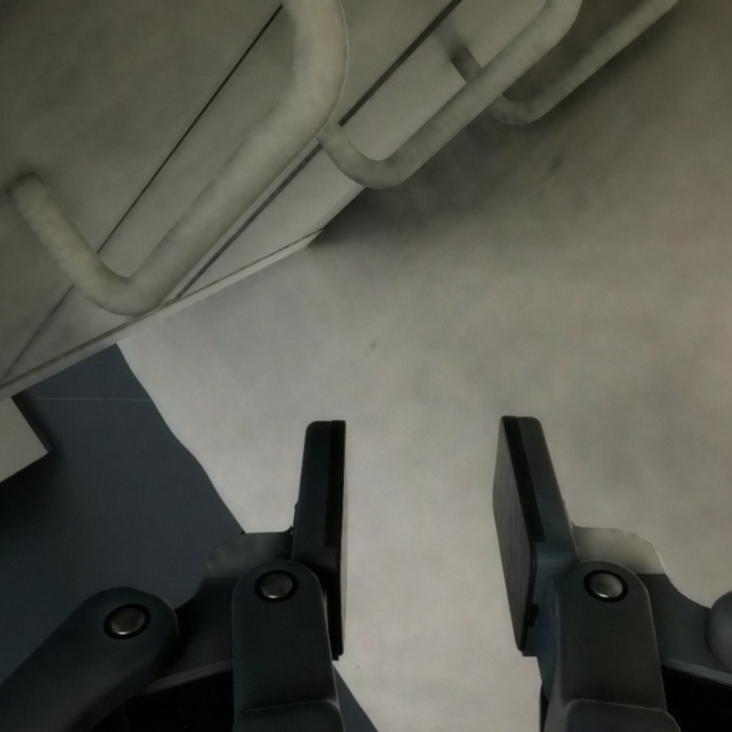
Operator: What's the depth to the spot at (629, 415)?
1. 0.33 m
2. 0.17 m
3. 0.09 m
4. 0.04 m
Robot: 1.
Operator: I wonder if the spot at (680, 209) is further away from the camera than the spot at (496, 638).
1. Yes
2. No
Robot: 2.
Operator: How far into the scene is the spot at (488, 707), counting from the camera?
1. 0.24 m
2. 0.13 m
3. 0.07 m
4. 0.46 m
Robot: 4.
